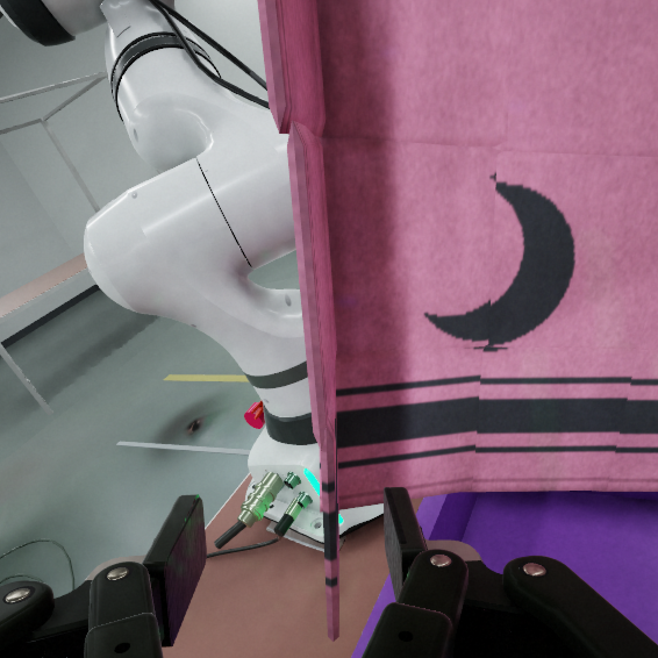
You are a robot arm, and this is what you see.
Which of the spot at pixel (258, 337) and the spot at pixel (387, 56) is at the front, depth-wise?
spot at pixel (387, 56)
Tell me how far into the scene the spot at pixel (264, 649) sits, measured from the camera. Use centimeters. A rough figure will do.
48
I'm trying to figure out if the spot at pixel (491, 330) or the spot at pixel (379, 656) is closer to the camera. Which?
spot at pixel (379, 656)
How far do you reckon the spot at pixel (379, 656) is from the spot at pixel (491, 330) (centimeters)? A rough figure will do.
17
